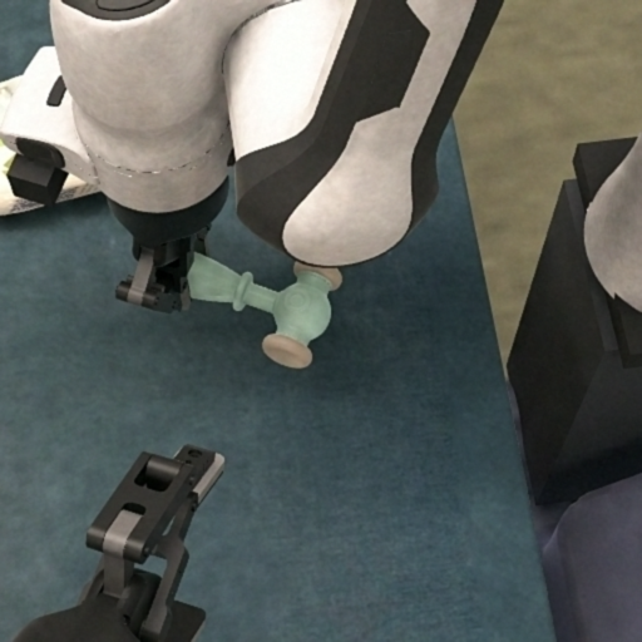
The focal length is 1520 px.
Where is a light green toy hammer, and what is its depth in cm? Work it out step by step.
Pixel: (310, 301)
Opposite edges: (190, 294), (329, 321)
Apparent size = √((329 − 190)² + (321 − 294)²) = 142 px
Actual size ≈ 9.5 cm
Distance from the camera = focal length × actual size ÷ apparent size = 1520 × 9.5 ÷ 142 = 101.7 cm
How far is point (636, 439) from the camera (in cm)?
125.6
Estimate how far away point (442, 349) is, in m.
1.068
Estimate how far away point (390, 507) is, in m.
1.019
